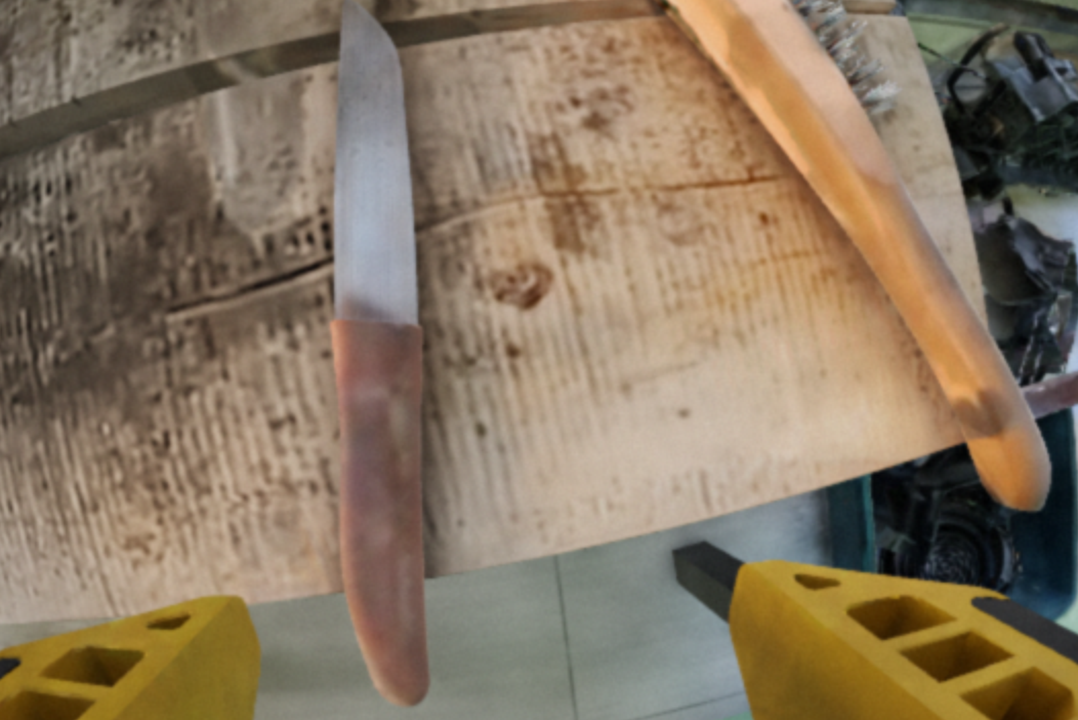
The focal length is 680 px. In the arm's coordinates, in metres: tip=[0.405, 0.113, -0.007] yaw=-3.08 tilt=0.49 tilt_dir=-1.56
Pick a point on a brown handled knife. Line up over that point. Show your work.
Brown handled knife: at (394, 530)
Where the gripper would land: (476, 527)
Error right in the image ≈ -0.020 m
Error up in the image ≈ 0.002 m
Image right, in the arm's axes = (cos(yaw), sin(yaw)) = (cos(-3.08), sin(-3.08)) = (-0.998, -0.062)
Image up, in the arm's axes = (-sin(yaw), cos(yaw)) = (0.062, -0.998)
Move = error right · image right + error up · image up = -0.020 · (-0.998, -0.062) + 0.002 · (0.062, -0.998) = (0.020, -0.001) m
Target = tip + move = (0.405, 0.113) + (0.020, -0.001) = (0.425, 0.112) m
Length of the move = √(0.020² + (-0.001)²) = 0.02002 m
Lined up already (within 0.02 m)? 0.02002 ≥ 0.02, so no
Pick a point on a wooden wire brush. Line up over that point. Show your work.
Wooden wire brush: at (822, 144)
Where the gripper would land: (476, 527)
Error right in the image ≈ 0.090 m
Error up in the image ≈ 0.089 m
Image right, in the arm's axes = (cos(yaw), sin(yaw)) = (cos(-3.08), sin(-3.08)) = (-0.998, -0.062)
Image up, in the arm's axes = (-sin(yaw), cos(yaw)) = (0.062, -0.998)
Move = error right · image right + error up · image up = 0.090 · (-0.998, -0.062) + 0.089 · (0.062, -0.998) = (-0.084, -0.094) m
Target = tip + move = (0.405, 0.113) + (-0.084, -0.094) = (0.321, 0.019) m
Length of the move = √((-0.084)² + (-0.094)²) = 0.126 m
Lined up already (within 0.02 m)? 0.126 ≥ 0.02, so no
